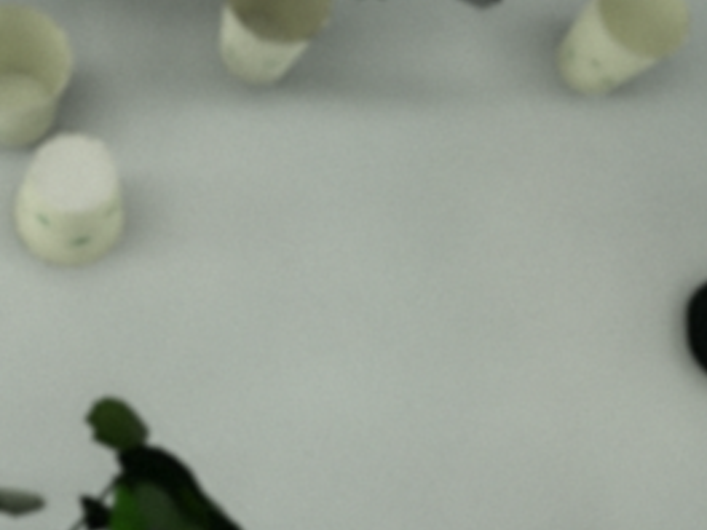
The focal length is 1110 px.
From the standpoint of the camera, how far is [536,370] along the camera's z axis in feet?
2.667

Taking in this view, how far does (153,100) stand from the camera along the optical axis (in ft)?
2.589

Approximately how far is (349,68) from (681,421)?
1.176 ft

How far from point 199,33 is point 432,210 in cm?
21.4

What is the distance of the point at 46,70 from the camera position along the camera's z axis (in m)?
0.744

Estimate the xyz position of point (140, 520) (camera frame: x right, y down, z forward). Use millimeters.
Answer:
(-94, 113, 480)

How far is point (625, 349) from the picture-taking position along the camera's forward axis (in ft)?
2.746

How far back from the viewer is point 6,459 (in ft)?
2.277

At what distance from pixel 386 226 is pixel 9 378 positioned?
288 millimetres

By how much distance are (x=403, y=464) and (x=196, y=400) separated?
0.150 meters

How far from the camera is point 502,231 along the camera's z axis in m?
0.836

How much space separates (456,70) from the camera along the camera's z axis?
2.831ft

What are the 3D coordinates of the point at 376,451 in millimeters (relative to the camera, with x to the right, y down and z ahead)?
(15, 128, 763)

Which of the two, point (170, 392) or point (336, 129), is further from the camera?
point (336, 129)

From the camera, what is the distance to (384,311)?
79.3cm

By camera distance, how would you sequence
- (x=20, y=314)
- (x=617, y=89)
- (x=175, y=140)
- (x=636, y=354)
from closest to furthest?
(x=20, y=314) → (x=175, y=140) → (x=636, y=354) → (x=617, y=89)

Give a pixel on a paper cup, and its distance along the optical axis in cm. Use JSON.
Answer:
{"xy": [593, 57], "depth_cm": 83.9}

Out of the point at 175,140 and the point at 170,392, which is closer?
the point at 170,392
